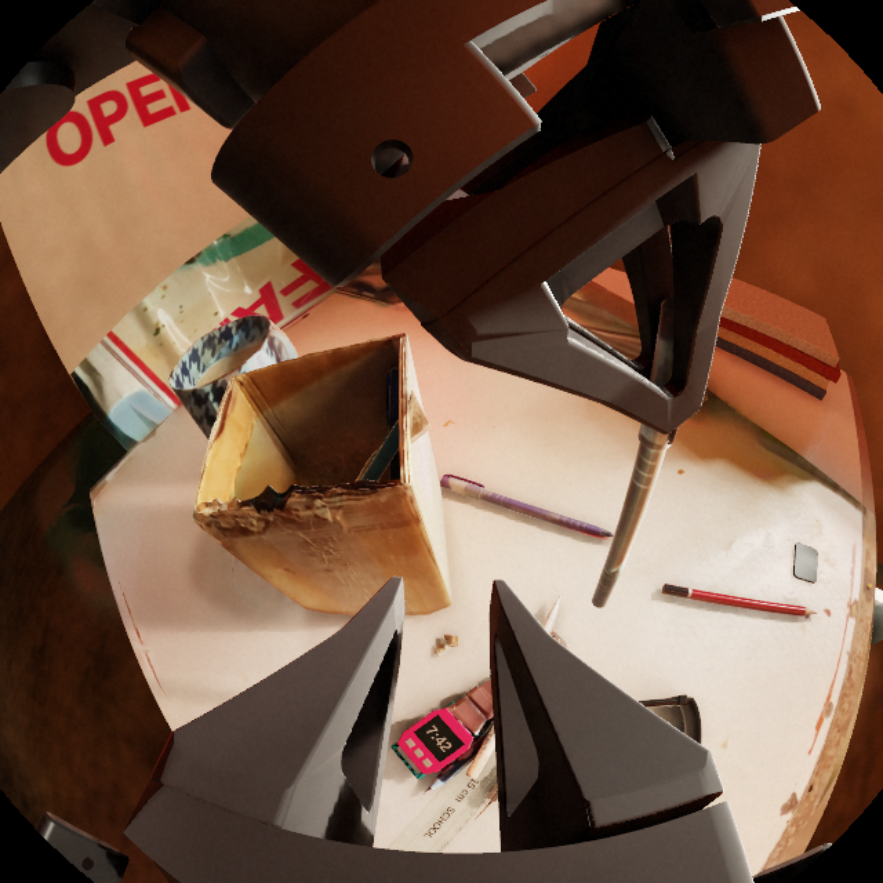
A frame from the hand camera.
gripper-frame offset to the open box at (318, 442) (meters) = left: 0.103, down: 0.028, forward: 0.181
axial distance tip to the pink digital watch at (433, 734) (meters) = 0.036
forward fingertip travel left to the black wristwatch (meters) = 0.015
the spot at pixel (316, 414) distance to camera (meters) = 0.264
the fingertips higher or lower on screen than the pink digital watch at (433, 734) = higher
